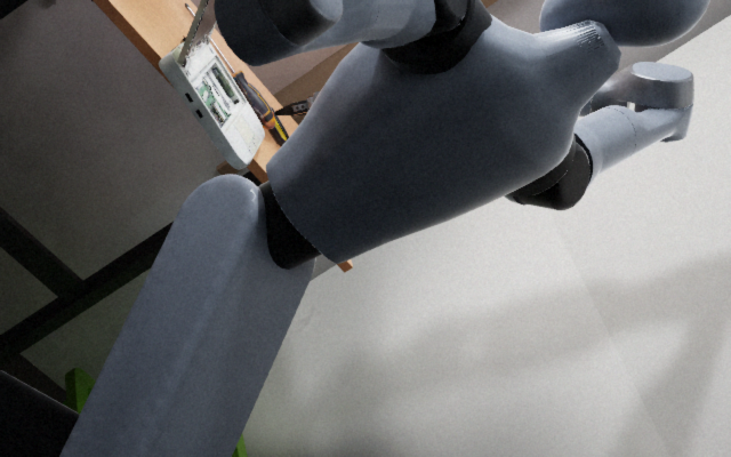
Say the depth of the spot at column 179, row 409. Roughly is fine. About 6 feet from the camera.
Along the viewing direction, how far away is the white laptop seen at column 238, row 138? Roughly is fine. I'd estimate 7 feet.
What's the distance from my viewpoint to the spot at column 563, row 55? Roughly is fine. I'd say 6 feet.
